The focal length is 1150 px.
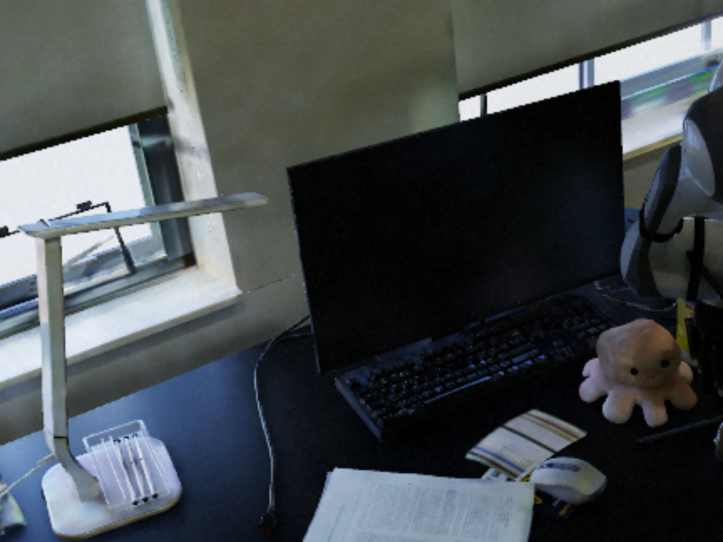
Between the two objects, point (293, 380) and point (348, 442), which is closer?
point (348, 442)

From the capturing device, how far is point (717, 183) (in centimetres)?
94.4

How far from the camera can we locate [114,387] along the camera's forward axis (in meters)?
1.949

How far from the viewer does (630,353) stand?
160.0 cm

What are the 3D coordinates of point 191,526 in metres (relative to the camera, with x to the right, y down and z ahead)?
(-0.225, 0.339, 1.520)

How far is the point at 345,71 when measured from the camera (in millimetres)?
1953

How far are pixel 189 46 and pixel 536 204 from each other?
0.594 m

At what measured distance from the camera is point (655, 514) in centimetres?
143.7

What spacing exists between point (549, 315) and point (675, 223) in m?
0.605

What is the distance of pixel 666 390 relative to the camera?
1617 mm

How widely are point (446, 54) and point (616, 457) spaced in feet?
2.731

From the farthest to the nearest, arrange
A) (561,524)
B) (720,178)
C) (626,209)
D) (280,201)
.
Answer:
(626,209) > (280,201) > (561,524) > (720,178)

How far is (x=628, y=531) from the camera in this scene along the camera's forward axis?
4.646ft

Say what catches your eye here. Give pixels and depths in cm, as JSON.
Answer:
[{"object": "black keyboard", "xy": [541, 343], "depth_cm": 176.8}, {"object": "black computer monitor", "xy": [514, 186], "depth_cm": 167.7}, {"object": "desk lamp", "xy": [72, 507], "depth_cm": 156.7}, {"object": "white mouse", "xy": [551, 475], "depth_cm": 147.8}]

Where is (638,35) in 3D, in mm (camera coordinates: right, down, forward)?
(561, -477, 2323)

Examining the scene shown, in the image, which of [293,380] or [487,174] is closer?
[487,174]

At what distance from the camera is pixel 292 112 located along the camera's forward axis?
75.99 inches

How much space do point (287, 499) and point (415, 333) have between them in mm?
313
